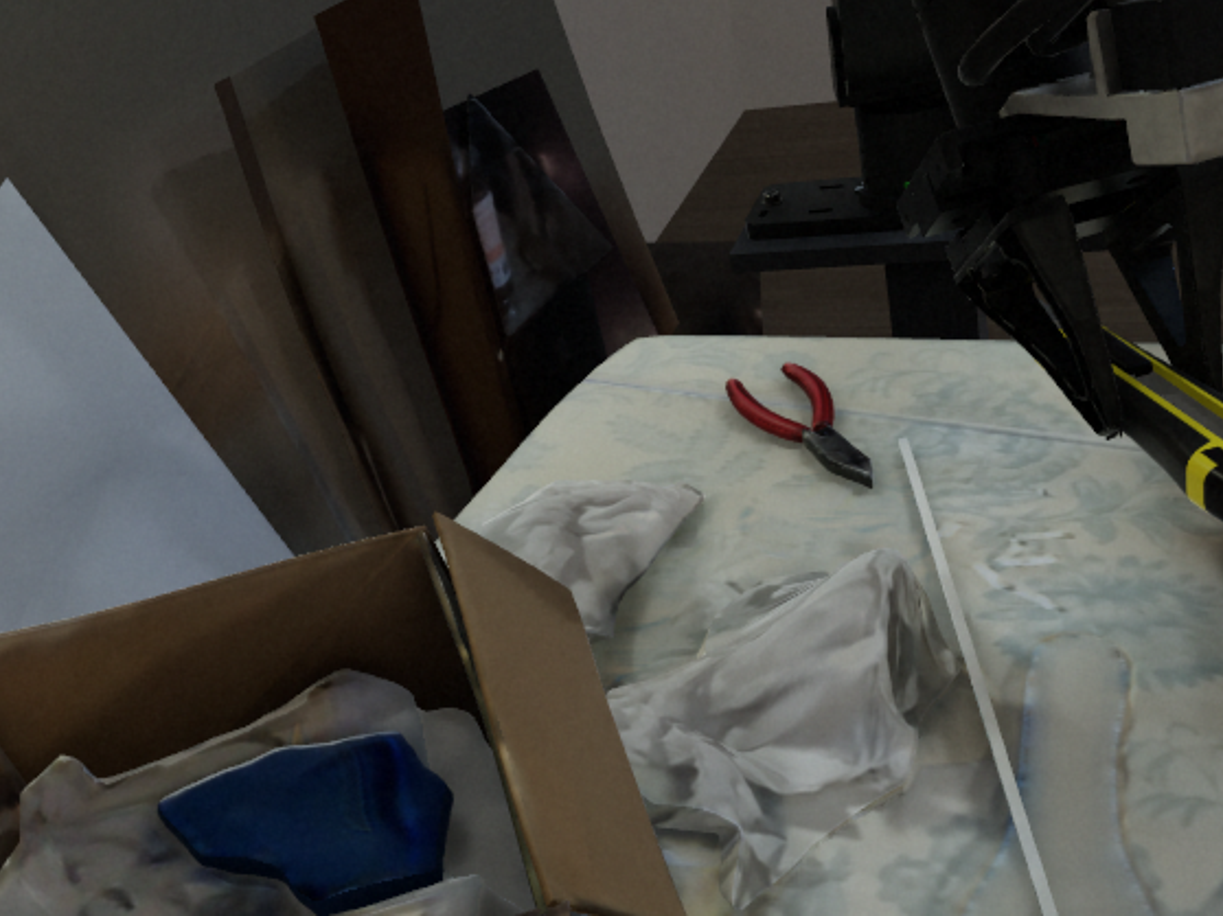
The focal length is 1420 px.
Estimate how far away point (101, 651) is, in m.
0.432
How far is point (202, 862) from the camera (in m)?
0.382
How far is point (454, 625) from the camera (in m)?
0.392
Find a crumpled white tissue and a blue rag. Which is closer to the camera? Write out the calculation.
Crumpled white tissue: at (781, 759), depth ≈ 46.1 cm
Blue rag: at (338, 829), depth ≈ 37.6 cm
Comparison: 37.6 < 46.1
Closer: blue rag
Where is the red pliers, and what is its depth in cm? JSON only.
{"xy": [836, 459], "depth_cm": 61.9}
